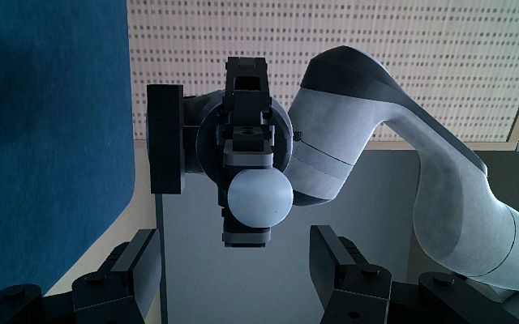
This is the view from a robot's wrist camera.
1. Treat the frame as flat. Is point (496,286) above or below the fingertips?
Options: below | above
below
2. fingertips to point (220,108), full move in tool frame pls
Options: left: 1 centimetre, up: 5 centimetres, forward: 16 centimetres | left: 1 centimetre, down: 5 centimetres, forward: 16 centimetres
left: 1 centimetre, up: 5 centimetres, forward: 16 centimetres
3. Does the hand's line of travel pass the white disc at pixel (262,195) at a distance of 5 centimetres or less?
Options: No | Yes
Yes
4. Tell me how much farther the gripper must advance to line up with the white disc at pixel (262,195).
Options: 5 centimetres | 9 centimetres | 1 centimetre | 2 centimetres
2 centimetres
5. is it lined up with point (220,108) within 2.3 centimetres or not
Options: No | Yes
No
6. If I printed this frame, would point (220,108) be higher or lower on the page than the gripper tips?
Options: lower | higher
higher
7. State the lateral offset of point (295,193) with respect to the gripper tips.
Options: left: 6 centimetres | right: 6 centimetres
right: 6 centimetres
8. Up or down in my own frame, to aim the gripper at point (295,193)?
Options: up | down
down
